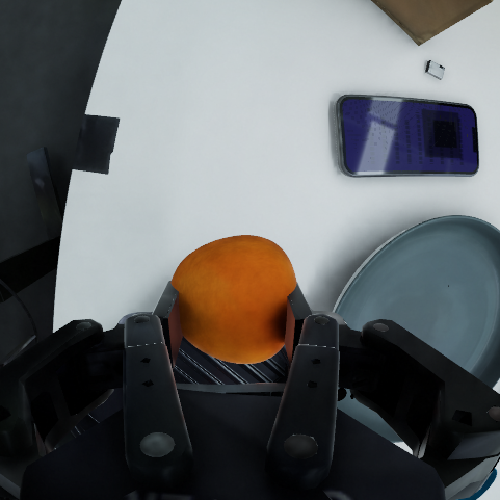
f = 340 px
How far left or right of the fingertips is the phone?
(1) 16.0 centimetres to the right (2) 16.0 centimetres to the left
(1) 16.0 centimetres to the right
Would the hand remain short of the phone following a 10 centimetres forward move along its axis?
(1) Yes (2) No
(1) Yes
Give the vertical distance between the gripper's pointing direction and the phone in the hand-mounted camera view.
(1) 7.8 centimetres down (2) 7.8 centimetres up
(2) 7.8 centimetres up
